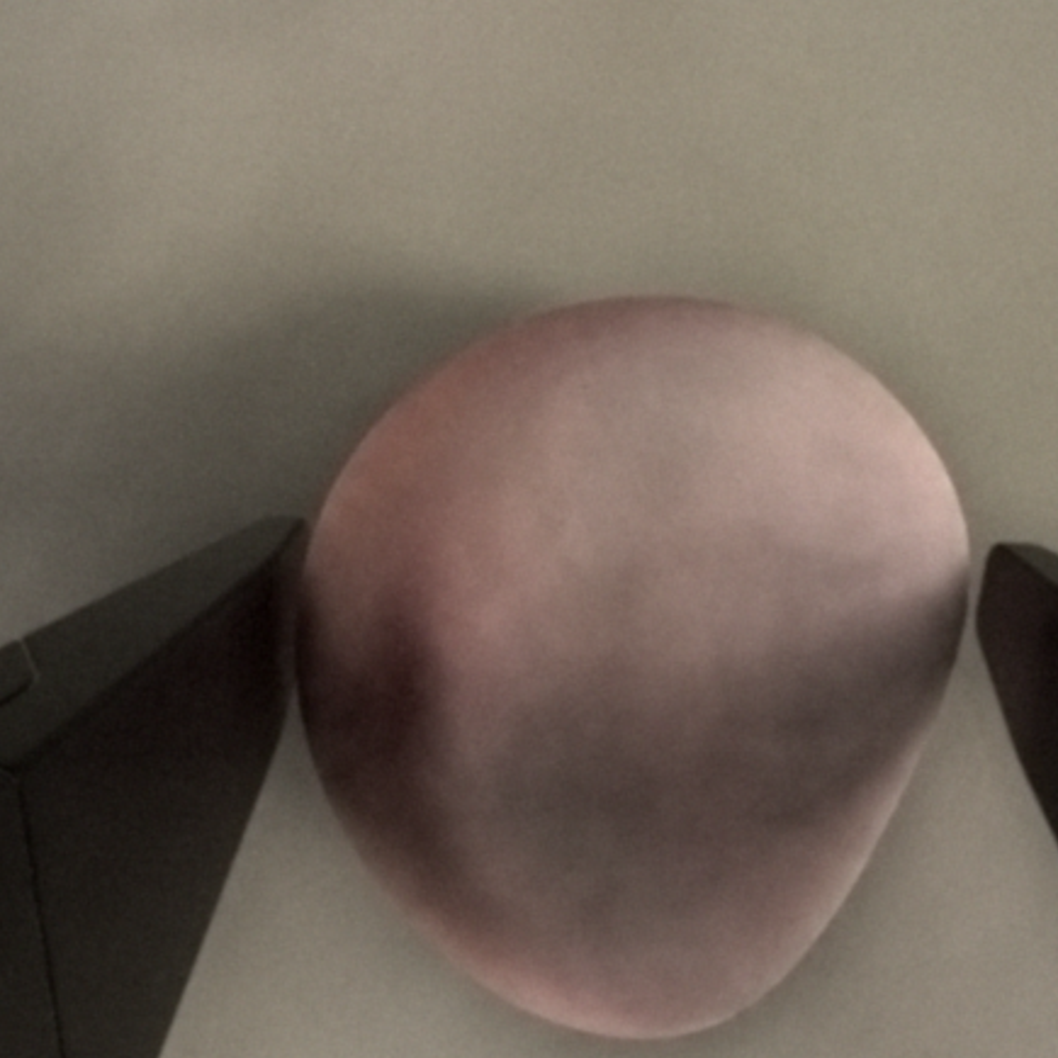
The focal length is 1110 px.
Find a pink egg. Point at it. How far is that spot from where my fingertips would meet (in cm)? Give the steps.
Where the fingertips would meet: pixel (646, 579), depth ≈ 11.3 cm
Pink egg: pixel (555, 747), depth ≈ 8.2 cm
Forward = object depth - fingertip depth = 8.2 - 11.3 = -3.1 cm
Right of the fingertips ≈ -0.9 cm
Down from the fingertips ≈ 0.8 cm
Straight-line distance = √(forward² + right² + down²) = √((-3.1)² + (-0.9)² + 0.8²) = 3.3 cm
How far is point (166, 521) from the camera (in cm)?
13.7
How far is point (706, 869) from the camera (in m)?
0.089
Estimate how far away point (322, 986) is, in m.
0.125
